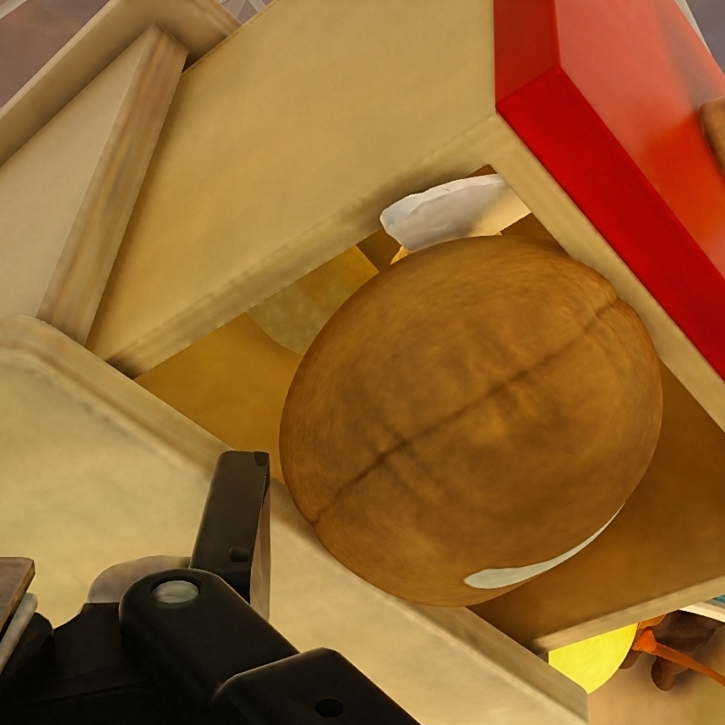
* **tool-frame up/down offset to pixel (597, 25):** Up by 67 mm
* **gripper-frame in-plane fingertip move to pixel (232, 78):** Left by 46 mm; up by 56 mm
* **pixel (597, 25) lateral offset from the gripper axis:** Right by 10 mm
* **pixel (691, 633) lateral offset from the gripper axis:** Right by 85 mm
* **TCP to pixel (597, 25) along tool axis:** 10 mm
